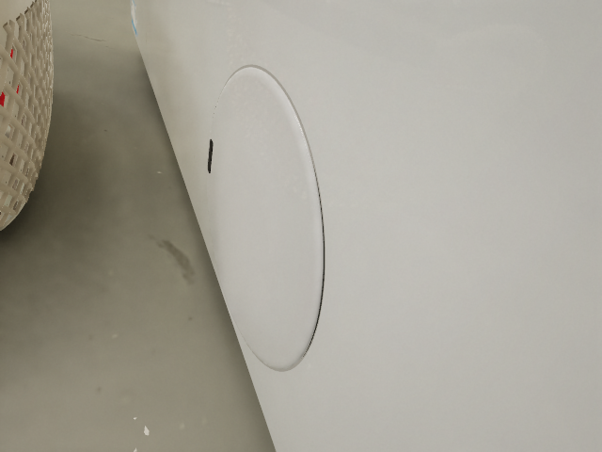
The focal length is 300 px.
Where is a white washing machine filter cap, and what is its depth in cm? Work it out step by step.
Location: (279, 250)
Edge pixels: (246, 67), (284, 369)
Span in the image = √((284 - 246)² + (369 - 67)²) = 304 px
Real span ≈ 9.8 cm
Distance = focal length · real span / span in the image = 300 · 9.8 / 304 = 9.7 cm
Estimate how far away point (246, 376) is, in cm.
16.4
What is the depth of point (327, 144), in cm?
6.6
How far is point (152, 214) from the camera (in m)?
0.229
